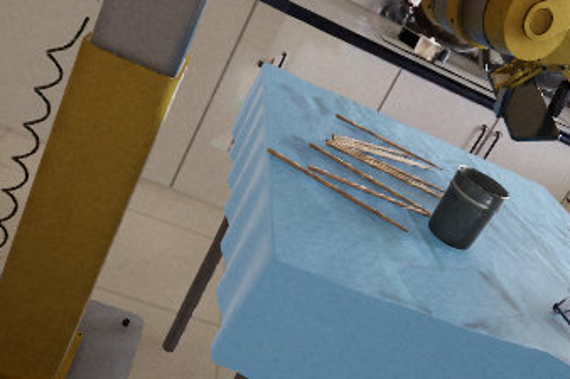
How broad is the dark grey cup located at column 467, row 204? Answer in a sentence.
The breadth of the dark grey cup located at column 467, row 204 is about 2.9 inches.
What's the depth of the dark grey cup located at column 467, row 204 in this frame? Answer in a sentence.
From the look of it, the dark grey cup located at column 467, row 204 is 32.7 inches from the camera.
